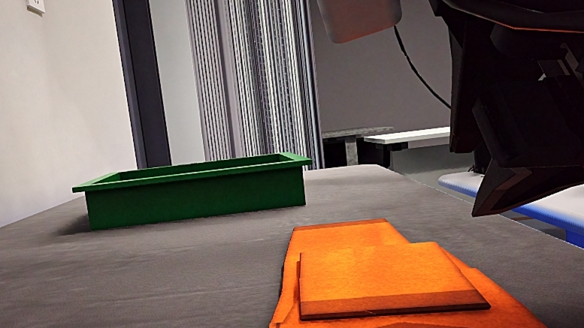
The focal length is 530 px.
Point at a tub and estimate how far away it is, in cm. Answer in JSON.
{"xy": [225, 188], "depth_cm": 80.1}
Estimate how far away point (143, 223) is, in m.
0.805
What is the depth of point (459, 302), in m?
0.300
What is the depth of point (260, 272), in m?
0.472
